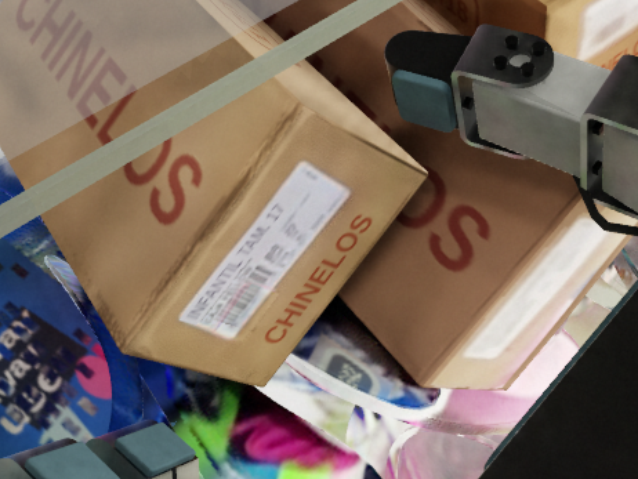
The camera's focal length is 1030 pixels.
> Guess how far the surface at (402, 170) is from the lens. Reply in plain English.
13.1 inches or so.
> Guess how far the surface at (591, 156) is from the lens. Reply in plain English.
11.4 inches or so.
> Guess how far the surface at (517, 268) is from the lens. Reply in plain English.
13.7 inches or so.
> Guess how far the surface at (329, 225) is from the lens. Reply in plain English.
13.0 inches or so.
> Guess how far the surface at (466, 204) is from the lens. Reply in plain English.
14.2 inches or so.
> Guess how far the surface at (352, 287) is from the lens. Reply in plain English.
14.9 inches or so.
